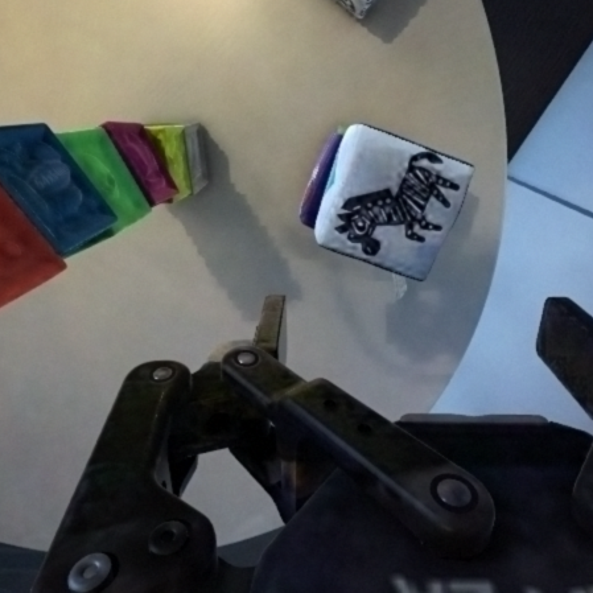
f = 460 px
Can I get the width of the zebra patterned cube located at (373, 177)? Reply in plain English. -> About 3.2 inches across.
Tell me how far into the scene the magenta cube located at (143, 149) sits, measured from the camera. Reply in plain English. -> I'd say 12.0 inches.
